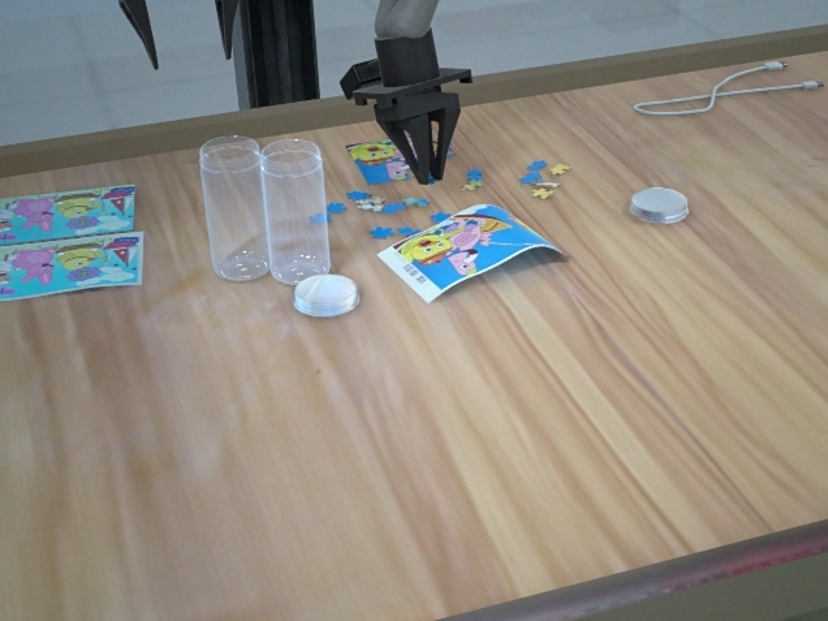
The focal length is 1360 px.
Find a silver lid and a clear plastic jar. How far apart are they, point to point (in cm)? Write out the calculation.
Silver lid: at (341, 300), depth ≈ 117.9 cm
Clear plastic jar: at (296, 253), depth ≈ 120.1 cm
Gap across the image ≈ 6.0 cm
Depth gap = 120.1 - 117.9 = 2.2 cm
Total distance = √(gap across the image² + depth gap²) = √(6.0² + 2.2²) = 6.4 cm
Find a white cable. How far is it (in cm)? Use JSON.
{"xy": [813, 85], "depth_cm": 158.7}
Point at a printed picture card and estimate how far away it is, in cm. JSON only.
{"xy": [25, 261], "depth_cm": 126.8}
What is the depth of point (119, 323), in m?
1.175
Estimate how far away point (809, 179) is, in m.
1.393
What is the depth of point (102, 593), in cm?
89.3
